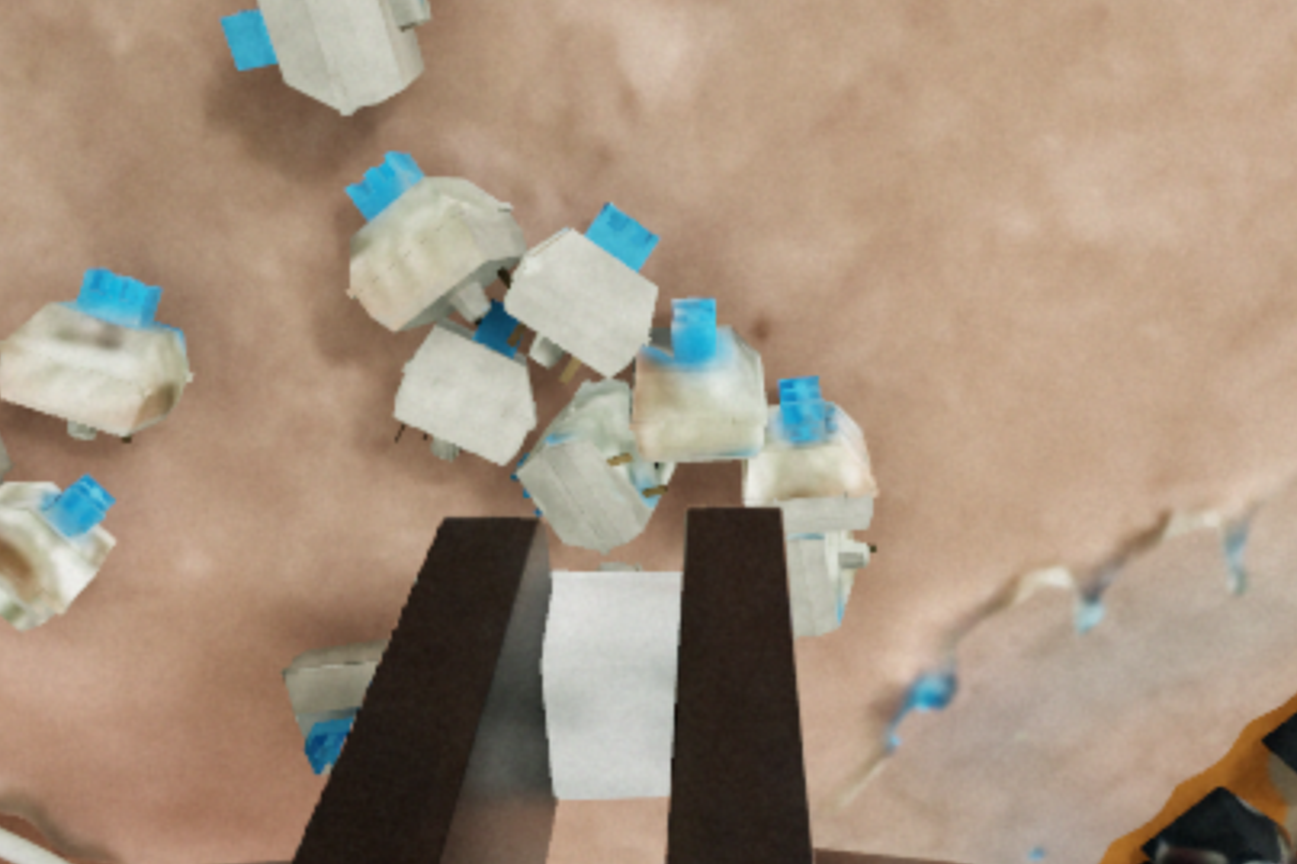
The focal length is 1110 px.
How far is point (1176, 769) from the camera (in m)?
0.16
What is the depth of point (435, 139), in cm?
11.8
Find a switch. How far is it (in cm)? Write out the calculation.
Location: (614, 489)
Edges: (549, 425), (652, 510)
Span in pixels = √((652 - 549)² + (510 - 425)²) = 134 px
Real span ≈ 1.5 cm
Distance from the camera = focal length · real span / span in pixels = 1110 · 1.5 / 134 = 12.4 cm
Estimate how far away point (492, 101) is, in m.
0.12
